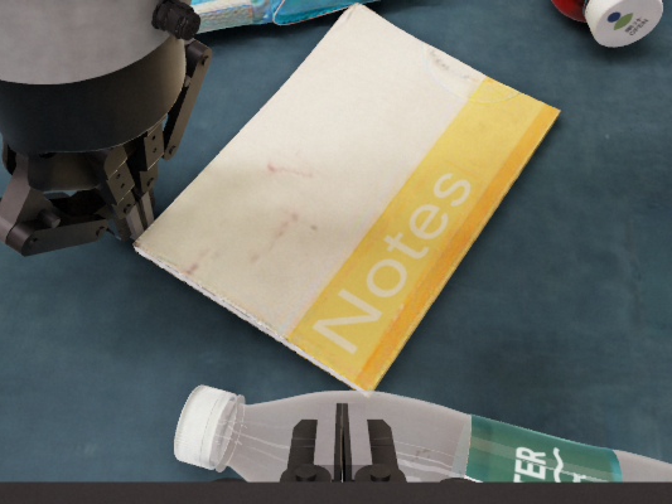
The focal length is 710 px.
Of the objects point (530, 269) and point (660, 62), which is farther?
point (660, 62)

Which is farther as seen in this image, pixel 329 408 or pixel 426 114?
pixel 426 114

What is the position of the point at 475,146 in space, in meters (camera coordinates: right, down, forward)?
(0.079, -0.059, 0.398)

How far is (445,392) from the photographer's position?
33.3cm

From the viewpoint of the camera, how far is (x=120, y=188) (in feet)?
1.00

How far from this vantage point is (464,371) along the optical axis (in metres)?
0.34

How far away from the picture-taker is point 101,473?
315 mm

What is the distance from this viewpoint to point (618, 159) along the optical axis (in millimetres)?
403

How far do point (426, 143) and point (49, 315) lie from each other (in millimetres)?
220

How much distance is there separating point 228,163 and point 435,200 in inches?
4.56

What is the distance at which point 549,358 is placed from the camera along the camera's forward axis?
0.34 m

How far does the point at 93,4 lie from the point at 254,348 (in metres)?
0.20

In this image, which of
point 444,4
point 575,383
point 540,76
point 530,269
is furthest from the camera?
point 444,4

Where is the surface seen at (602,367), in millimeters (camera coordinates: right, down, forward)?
(128, 55, 340)

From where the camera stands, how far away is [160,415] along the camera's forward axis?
12.91 inches

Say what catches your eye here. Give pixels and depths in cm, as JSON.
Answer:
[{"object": "notebook", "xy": [419, 136], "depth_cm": 40.1}]

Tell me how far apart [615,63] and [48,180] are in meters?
0.35

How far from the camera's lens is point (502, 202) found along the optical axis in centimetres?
38.8
